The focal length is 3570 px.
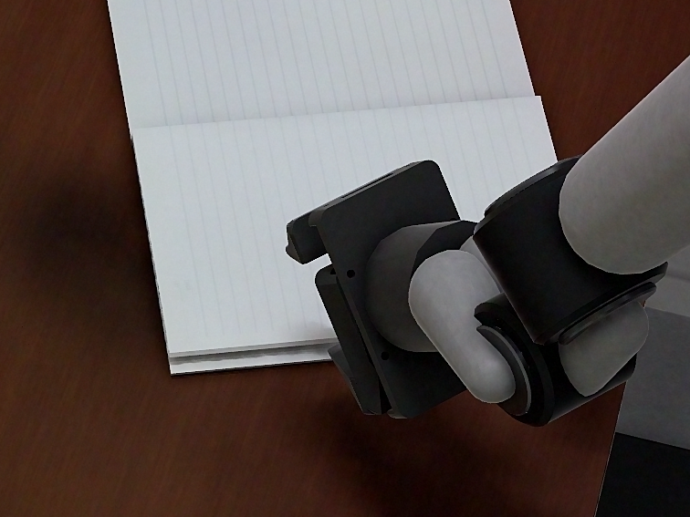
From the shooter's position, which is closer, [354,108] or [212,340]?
[212,340]

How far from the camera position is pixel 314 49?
185.0 cm

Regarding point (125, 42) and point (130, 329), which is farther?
point (125, 42)

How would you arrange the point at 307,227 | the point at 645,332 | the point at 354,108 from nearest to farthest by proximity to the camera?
the point at 645,332, the point at 307,227, the point at 354,108

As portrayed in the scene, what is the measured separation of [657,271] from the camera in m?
1.45

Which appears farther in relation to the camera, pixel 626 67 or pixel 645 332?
pixel 626 67

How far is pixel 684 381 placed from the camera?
242.4cm

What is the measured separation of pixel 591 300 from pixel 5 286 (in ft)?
1.34

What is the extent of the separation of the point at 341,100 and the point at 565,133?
0.12 m

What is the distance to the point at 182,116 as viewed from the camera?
5.954 ft

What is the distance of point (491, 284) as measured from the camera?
1.53 meters

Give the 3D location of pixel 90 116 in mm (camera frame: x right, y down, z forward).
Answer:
(-129, -72, 1818)

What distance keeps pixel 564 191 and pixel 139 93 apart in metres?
0.45

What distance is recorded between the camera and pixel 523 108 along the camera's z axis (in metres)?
1.82

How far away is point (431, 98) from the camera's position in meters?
1.83

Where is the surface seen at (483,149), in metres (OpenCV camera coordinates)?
(0.070, -0.055, 1.802)

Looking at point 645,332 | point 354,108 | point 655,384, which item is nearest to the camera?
point 645,332

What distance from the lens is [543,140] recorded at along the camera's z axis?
1.81 m

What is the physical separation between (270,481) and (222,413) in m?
0.05

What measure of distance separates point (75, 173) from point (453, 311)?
0.34 m

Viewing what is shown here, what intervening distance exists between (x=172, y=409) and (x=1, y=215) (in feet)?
0.48

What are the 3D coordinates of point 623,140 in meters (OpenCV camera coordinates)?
(0.108, -0.046, 1.382)

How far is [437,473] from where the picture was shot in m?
1.69
